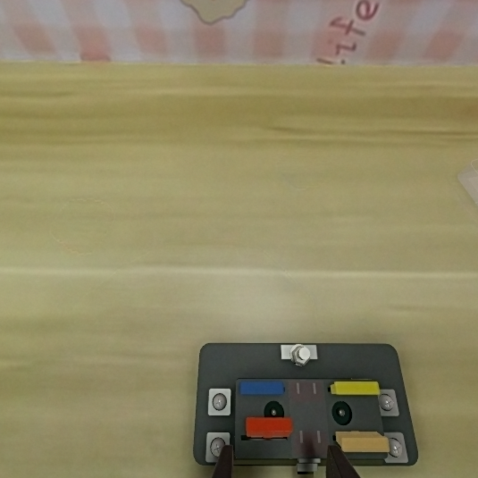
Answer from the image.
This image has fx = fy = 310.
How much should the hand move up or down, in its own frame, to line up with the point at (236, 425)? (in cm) 1.7 cm down
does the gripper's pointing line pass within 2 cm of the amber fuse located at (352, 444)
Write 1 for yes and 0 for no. 0
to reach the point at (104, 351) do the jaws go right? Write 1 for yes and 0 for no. 0
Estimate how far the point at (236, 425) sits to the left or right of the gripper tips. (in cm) 1.5 cm left
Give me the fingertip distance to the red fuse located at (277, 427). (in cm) about 1.9 cm
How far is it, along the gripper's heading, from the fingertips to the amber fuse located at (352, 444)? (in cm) about 1.4 cm
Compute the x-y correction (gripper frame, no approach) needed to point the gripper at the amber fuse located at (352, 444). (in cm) 2.9 cm right, 1.2 cm down
